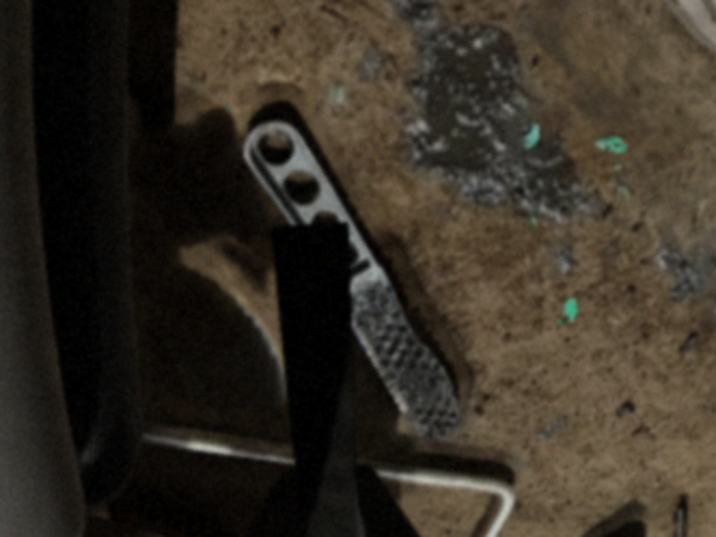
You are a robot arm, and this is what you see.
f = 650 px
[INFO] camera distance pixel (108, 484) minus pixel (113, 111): 0.04 m.
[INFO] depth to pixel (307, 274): 0.09 m.
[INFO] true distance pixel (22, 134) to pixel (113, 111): 0.07 m.
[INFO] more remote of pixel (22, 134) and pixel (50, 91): Pixel (50, 91).
